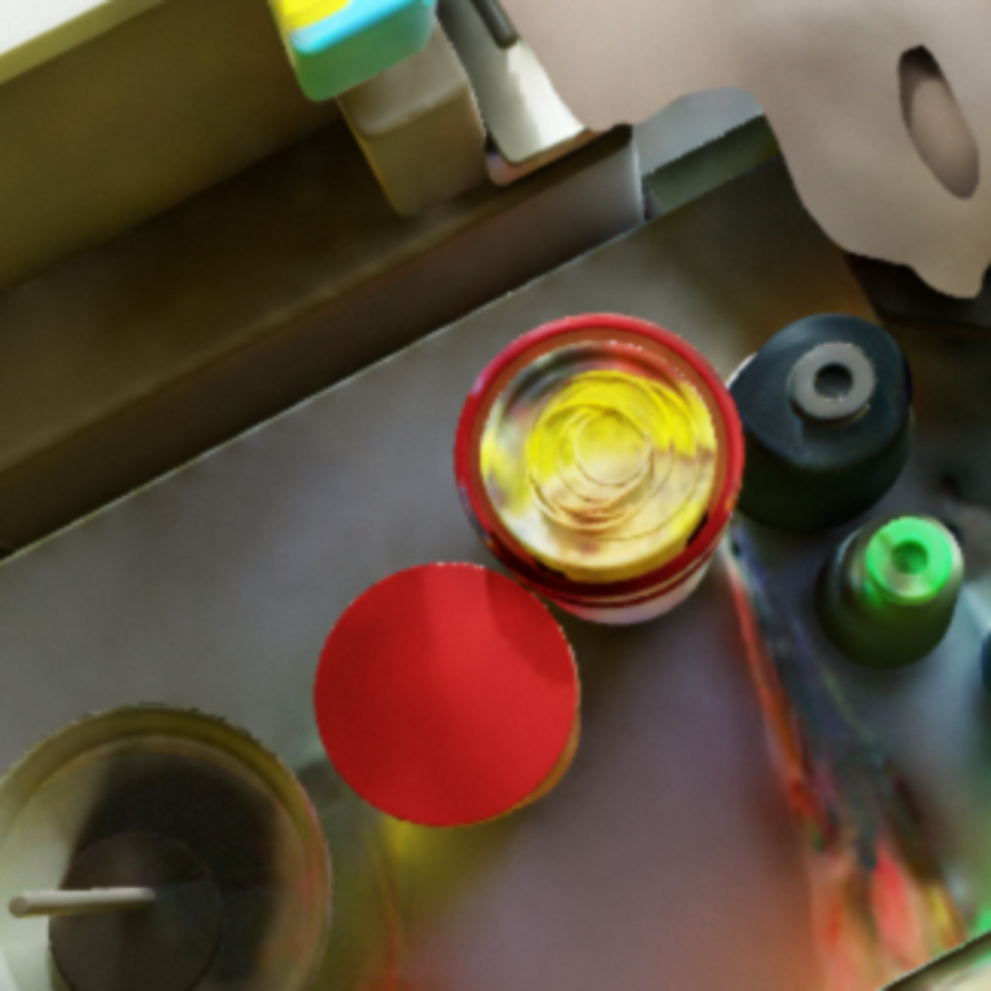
- The round red-rimmed container at (573, 430) is how far from the camera? I need it in cm. Just the number.
= 50
- 10 cm wide hole, the red cylinder at (460, 664) pass or not
= Yes
